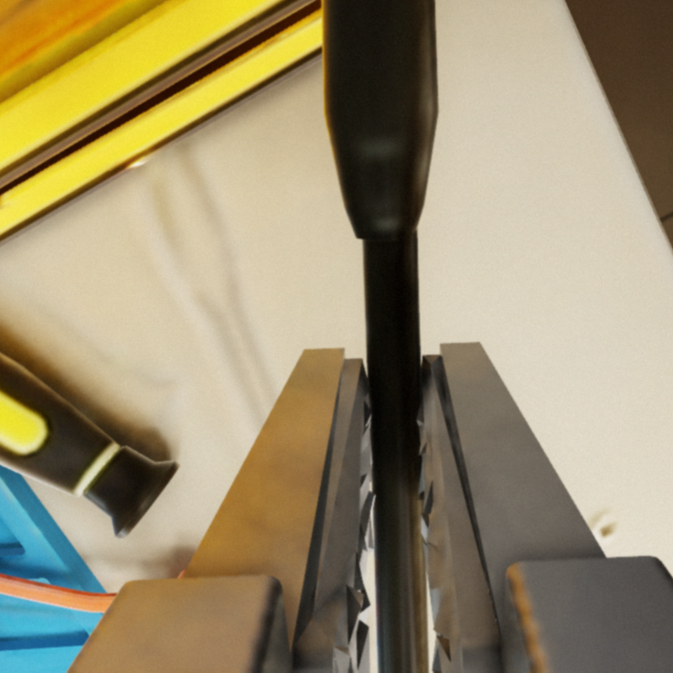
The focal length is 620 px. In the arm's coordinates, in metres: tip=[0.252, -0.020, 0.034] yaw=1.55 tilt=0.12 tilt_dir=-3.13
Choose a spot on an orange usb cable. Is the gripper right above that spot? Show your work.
Orange usb cable: pixel (3, 583)
Going straight down, the gripper lands at: (394, 305)
Gap right in the picture ≈ -0.085 m
Gap up in the picture ≈ -0.056 m
Picture right, in the arm's axes = (cos(yaw), sin(yaw)) = (cos(1.55), sin(1.55)) = (0.021, 1.000)
Picture up, in the arm's axes = (-sin(yaw), cos(yaw)) = (-1.000, 0.021)
Move = gap right × picture right + gap up × picture up = -0.085 × (0.021, 1.000) + (-0.056) × (-1.000, 0.021) = (0.054, -0.086) m
Target = tip + move = (0.252, -0.020) + (0.054, -0.086) = (0.306, -0.106) m
Distance to move = √(0.054² + (-0.086)²) = 0.102 m
Lined up (within 0.02 m)? 0.102 ≥ 0.02, so no
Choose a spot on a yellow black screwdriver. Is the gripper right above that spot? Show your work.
Yellow black screwdriver: pixel (1, 430)
Going straight down, the gripper lands at: (394, 305)
Gap right in the picture ≈ -0.073 m
Gap up in the picture ≈ -0.018 m
Picture right, in the arm's axes = (cos(yaw), sin(yaw)) = (cos(1.55), sin(1.55)) = (0.021, 1.000)
Picture up, in the arm's axes = (-sin(yaw), cos(yaw)) = (-1.000, 0.021)
Move = gap right × picture right + gap up × picture up = -0.073 × (0.021, 1.000) + (-0.018) × (-1.000, 0.021) = (0.016, -0.073) m
Target = tip + move = (0.252, -0.020) + (0.016, -0.073) = (0.268, -0.093) m
Distance to move = √(0.016² + (-0.073)²) = 0.075 m
Lined up (within 0.02 m)? 0.075 ≥ 0.02, so no
